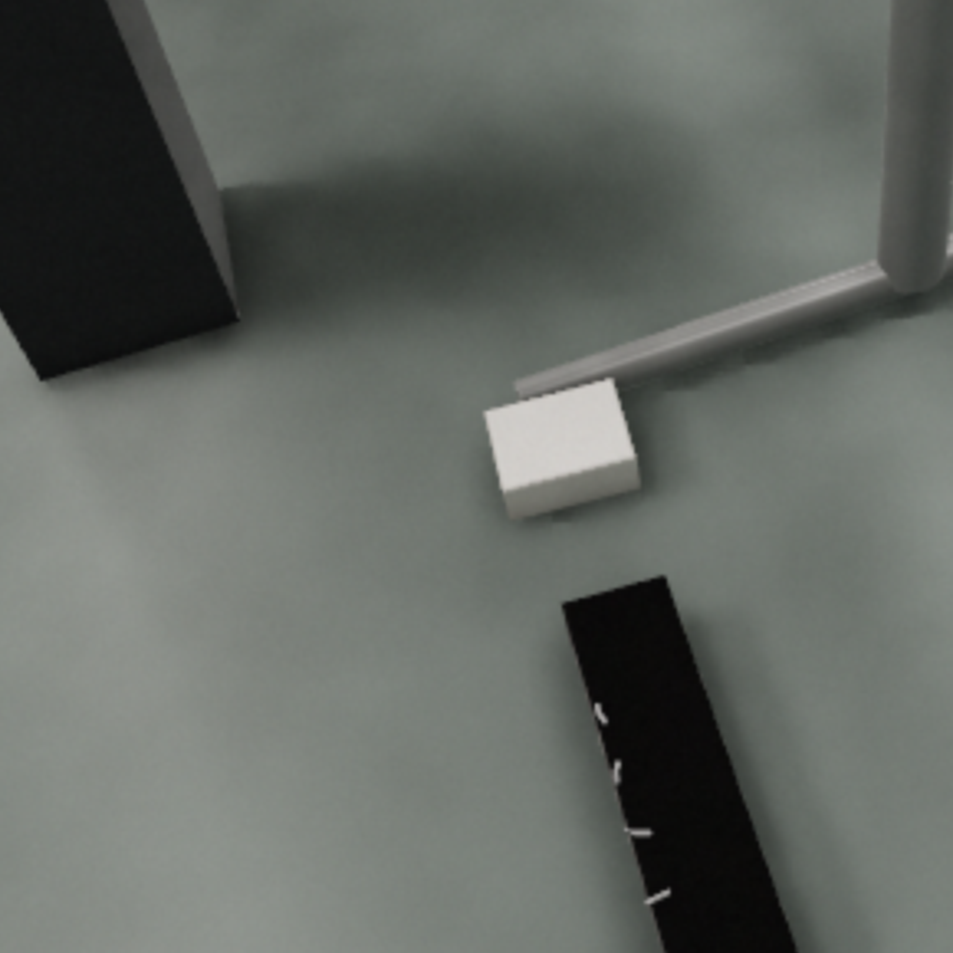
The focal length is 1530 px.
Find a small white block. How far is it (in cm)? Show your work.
Position in the image: (573, 425)
Endpoints: (496, 466), (627, 433)
Size in the image = √((627 - 496)² + (466 - 433)²) = 135 px
Physical size ≈ 7.4 cm
Distance from the camera = focal length × physical size / size in the image = 1530 × 7.4 / 135 = 83.9 cm
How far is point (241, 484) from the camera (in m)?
0.930
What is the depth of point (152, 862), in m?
0.801
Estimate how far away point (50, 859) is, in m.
0.817
